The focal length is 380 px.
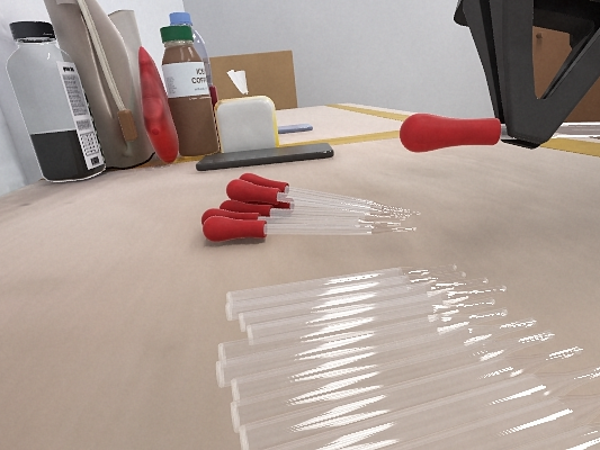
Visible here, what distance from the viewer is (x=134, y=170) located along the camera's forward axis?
1.659ft

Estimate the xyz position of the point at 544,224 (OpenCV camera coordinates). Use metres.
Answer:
(0.132, 0.000, 0.202)

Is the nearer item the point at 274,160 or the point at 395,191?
the point at 395,191

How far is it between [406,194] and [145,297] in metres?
0.191

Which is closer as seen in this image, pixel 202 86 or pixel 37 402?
pixel 37 402

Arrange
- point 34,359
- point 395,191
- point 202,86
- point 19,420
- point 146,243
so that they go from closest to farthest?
1. point 19,420
2. point 34,359
3. point 146,243
4. point 395,191
5. point 202,86

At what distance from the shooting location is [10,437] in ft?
0.349

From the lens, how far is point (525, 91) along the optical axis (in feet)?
0.463

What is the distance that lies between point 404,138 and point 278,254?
0.089 m

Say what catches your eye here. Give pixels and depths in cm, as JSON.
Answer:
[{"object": "red pouch", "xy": [153, 109], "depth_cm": 48.1}, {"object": "brown drink bottle", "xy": [176, 69], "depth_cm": 52.1}, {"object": "glass tube", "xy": [476, 431], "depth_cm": 8.2}, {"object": "dropper", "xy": [468, 133], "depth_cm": 14.5}]

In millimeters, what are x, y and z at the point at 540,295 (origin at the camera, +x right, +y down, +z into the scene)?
(90, 26, 141)

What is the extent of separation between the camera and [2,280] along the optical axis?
0.209 metres

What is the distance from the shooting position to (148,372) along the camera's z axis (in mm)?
125

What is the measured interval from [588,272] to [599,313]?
0.031 metres

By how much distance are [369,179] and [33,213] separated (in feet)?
0.973

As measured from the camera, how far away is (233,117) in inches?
19.76

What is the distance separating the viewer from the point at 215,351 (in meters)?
0.131

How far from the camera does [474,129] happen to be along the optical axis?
14.5 cm
